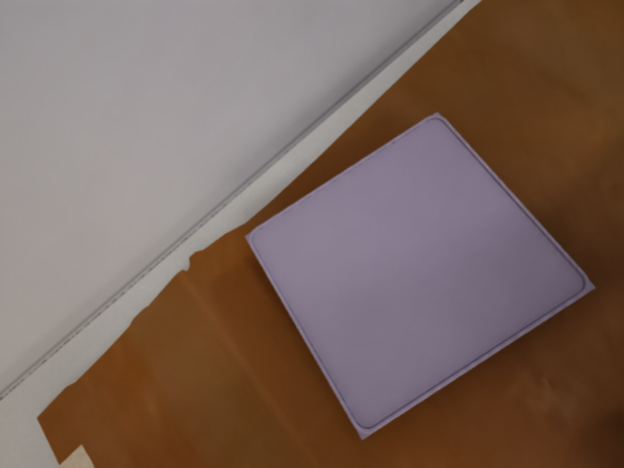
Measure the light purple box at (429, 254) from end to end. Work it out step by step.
True span: about 15.3 cm
Endpoints: (302, 338), (517, 198)
Apparent span = sqrt((517 - 302)^2 + (338 - 198)^2) = 257 px
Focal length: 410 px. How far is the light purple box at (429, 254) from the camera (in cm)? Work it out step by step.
Depth = focal length * true span / apparent span = 410 * 15.3 / 257 = 24.4 cm
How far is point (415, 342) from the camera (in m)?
0.23
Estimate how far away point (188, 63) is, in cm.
22.5
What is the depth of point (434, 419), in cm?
26.7
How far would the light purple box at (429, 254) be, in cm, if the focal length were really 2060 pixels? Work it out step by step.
Depth = focal length * true span / apparent span = 2060 * 15.3 / 257 = 122.6 cm
